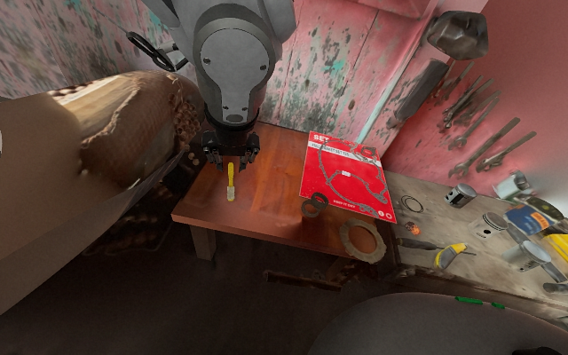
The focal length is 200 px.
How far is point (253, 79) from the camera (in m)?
0.16
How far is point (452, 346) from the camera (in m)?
0.26
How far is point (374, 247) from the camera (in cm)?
41.4
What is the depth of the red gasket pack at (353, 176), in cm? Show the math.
True size ~ 23.3 cm
Endpoints: (304, 162), (387, 186)
Size in the image = sqrt((387 - 304)**2 + (186 - 162)**2) = 86 px
Depth = focal length * true size / size in the image = 200 * 23.3 / 86 = 54.2 cm
